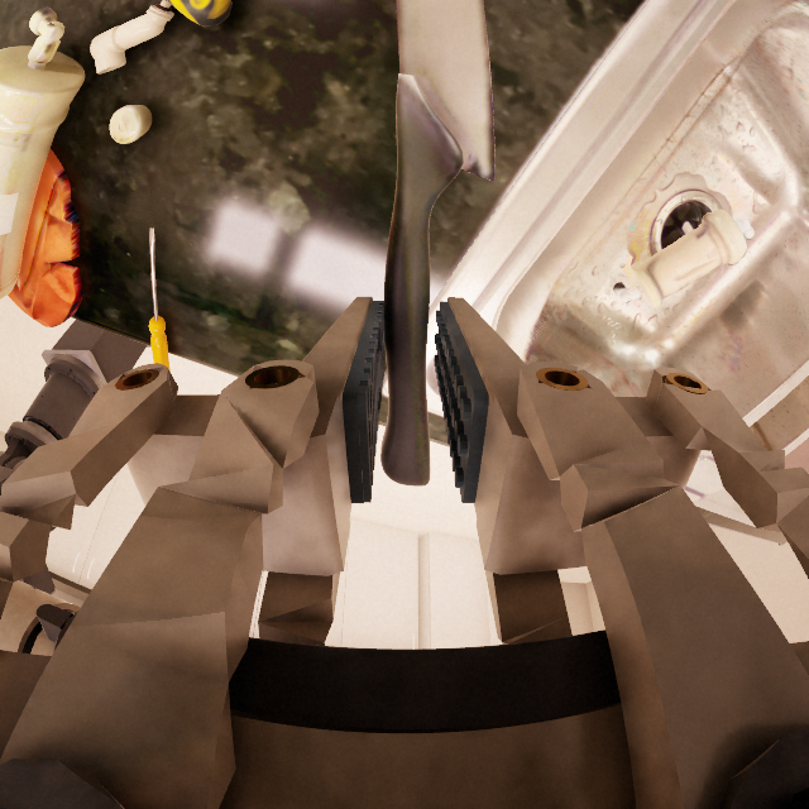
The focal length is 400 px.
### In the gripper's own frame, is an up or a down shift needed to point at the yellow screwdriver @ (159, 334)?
down

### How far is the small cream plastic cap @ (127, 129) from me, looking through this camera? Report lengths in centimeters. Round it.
13

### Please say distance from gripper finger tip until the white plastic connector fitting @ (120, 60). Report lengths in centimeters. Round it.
21

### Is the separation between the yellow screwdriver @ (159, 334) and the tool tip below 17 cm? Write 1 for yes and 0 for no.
0

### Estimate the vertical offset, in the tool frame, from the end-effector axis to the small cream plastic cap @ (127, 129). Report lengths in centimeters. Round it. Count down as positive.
-9

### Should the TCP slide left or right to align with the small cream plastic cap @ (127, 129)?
left

